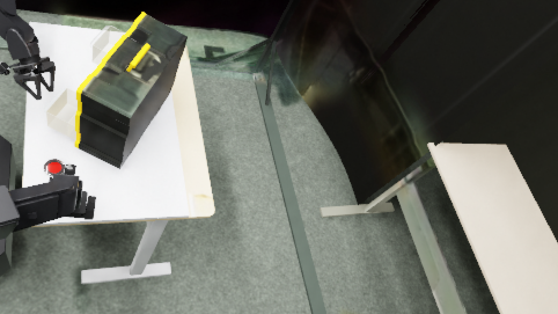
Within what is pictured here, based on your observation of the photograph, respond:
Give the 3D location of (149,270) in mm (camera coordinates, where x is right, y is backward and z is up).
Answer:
(-638, -2004, -535)

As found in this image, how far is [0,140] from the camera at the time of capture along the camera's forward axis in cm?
179.8

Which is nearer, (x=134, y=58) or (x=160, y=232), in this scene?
(x=134, y=58)

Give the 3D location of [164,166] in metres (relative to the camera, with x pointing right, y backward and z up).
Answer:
(-0.419, -1.492, -0.033)

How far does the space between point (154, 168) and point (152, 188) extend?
76mm

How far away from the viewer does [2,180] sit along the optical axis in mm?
1722

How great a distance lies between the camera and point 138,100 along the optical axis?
1208mm

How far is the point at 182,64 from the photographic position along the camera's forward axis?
177.9 cm

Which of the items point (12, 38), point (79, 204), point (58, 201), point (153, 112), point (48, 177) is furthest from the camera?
point (153, 112)

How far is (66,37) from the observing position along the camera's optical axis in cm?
159.4

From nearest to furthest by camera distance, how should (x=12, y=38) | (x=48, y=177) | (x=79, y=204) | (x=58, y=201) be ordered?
(x=58, y=201)
(x=79, y=204)
(x=12, y=38)
(x=48, y=177)

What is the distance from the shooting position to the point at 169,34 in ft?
4.535

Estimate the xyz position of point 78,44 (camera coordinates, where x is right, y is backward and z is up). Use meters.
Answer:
(-0.777, -1.599, 0.421)

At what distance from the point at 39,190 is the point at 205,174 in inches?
27.21

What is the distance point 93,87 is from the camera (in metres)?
1.168

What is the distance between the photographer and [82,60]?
1571mm

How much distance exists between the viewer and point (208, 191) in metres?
1.530

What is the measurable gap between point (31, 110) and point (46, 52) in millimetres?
260

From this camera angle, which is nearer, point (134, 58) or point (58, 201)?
point (58, 201)

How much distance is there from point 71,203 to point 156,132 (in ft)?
1.991

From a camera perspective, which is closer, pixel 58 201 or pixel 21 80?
pixel 58 201

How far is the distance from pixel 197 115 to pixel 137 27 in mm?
427

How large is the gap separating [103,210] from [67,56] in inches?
24.58
